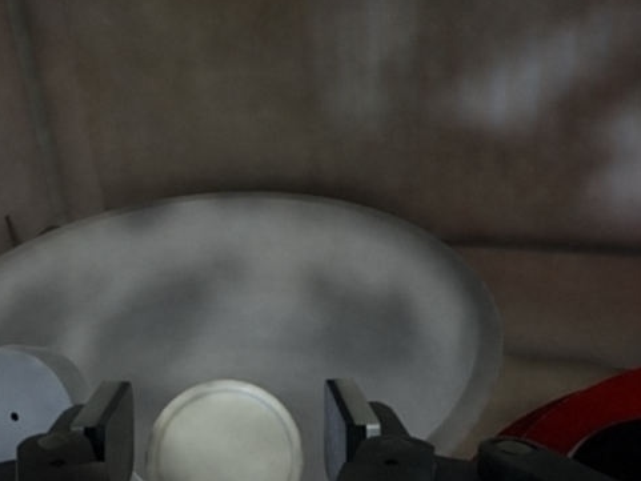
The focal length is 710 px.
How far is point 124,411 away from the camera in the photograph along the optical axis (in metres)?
0.150

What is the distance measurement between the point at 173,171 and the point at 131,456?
7.08 inches

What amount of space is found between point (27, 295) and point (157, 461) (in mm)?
132

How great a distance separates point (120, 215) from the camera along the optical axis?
0.956 feet

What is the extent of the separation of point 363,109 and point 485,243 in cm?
7.5

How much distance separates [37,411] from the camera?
0.179m

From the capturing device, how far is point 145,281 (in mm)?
303

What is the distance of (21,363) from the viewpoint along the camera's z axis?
17.7 cm

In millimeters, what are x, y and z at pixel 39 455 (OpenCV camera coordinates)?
(-46, 35, 114)

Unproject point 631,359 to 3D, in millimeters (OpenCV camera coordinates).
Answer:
(125, 48, 309)

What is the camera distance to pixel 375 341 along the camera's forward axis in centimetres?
28.6

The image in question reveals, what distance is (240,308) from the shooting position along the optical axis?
0.312m

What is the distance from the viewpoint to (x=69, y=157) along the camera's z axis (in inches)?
12.93

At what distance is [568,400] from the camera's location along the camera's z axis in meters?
0.264

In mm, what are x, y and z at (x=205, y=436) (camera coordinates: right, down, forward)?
(-28, 46, 169)
